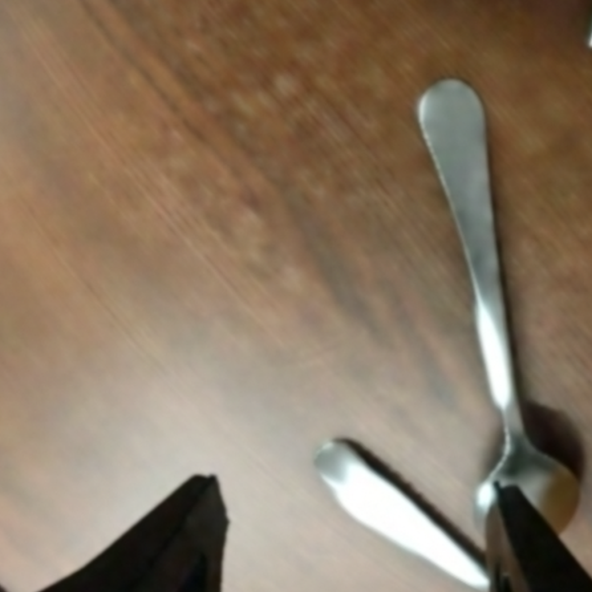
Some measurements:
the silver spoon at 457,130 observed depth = 16.1 cm
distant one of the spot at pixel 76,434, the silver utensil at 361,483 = The spot at pixel 76,434
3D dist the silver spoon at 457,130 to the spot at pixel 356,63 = 3.8 cm
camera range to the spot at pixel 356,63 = 16.4 cm
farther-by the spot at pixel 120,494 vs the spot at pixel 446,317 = 6.0 cm
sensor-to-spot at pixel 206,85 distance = 17.7 cm
